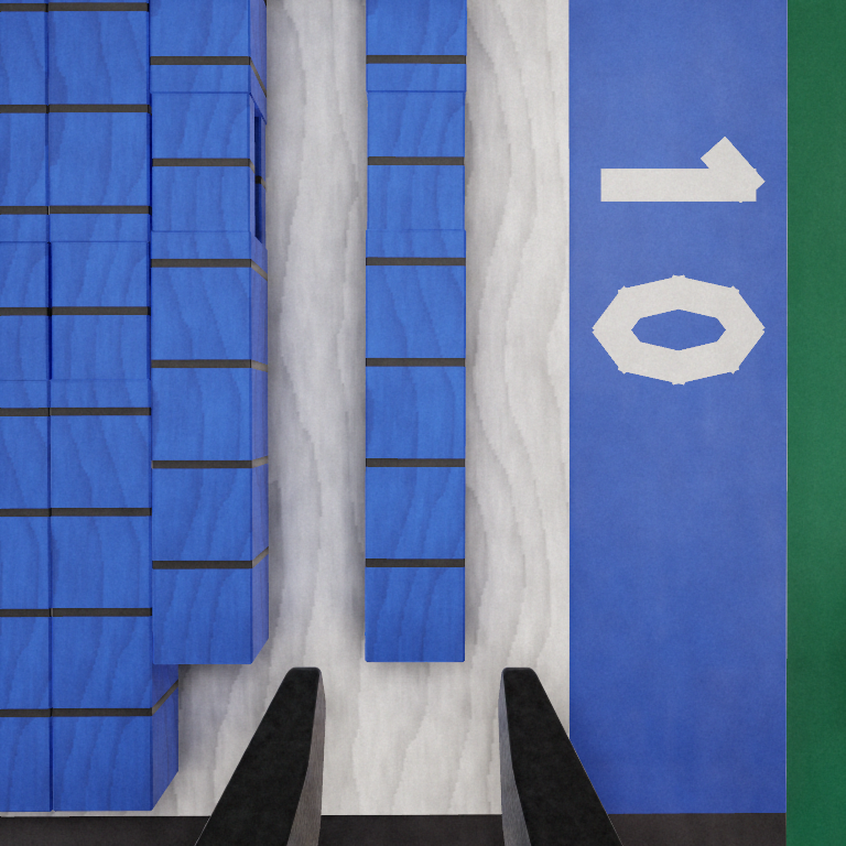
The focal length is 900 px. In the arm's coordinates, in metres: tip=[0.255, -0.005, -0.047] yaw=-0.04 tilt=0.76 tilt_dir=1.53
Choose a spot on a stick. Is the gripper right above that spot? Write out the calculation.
Stick: at (408, 170)
Where the gripper would land: (412, 648)
Offset right in the image ≈ -0.001 m
Offset up in the image ≈ 0.070 m
Image right, in the arm's axes = (cos(yaw), sin(yaw)) = (cos(-0.04), sin(-0.04)) = (0.999, -0.040)
Image up, in the arm's axes = (-sin(yaw), cos(yaw)) = (0.040, 0.999)
Move = offset right × image right + offset up × image up = -0.001 × (0.999, -0.040) + 0.070 × (0.040, 0.999) = (0.002, 0.070) m
New position = tip + move = (0.255, -0.005) + (0.002, 0.070) = (0.257, 0.065) m
Distance to move = √(0.002² + 0.070²) = 0.070 m
Lined up (within 0.02 m)? 0.070 ≥ 0.02, so no
